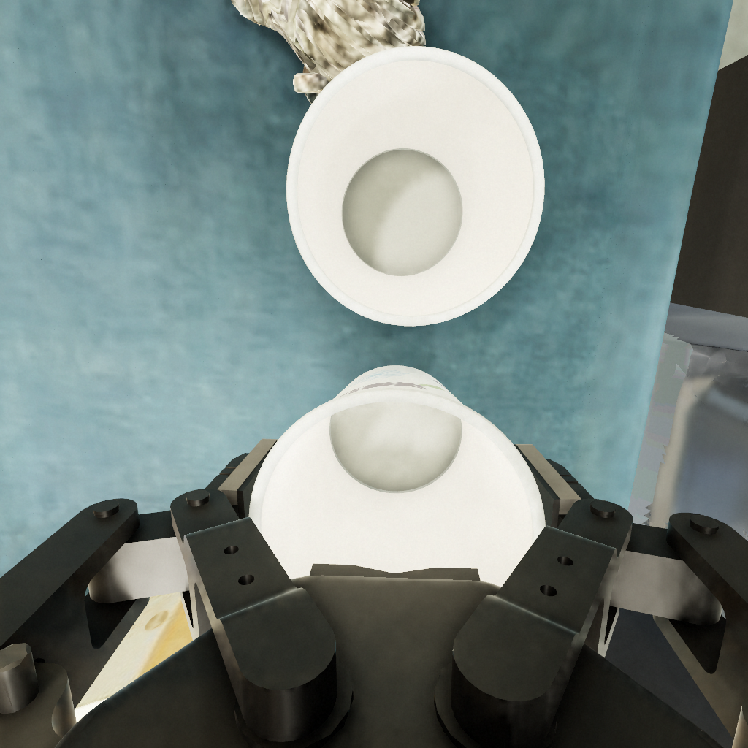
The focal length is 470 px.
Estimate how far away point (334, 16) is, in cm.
15.1
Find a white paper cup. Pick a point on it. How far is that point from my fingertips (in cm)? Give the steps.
Where the fingertips would meet: at (395, 465), depth: about 15.3 cm
White paper cup: at (386, 210), depth: about 20.5 cm
Forward = object depth - fingertip depth = 20.5 - 15.3 = 5.2 cm
Right of the fingertips: about -0.2 cm
Down from the fingertips: about -10.2 cm
Total distance = sqrt(forward^2 + right^2 + down^2) = sqrt(5.2^2 + (-0.2)^2 + (-10.2)^2) = 11.5 cm
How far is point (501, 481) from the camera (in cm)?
13.8
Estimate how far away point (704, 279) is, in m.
0.29
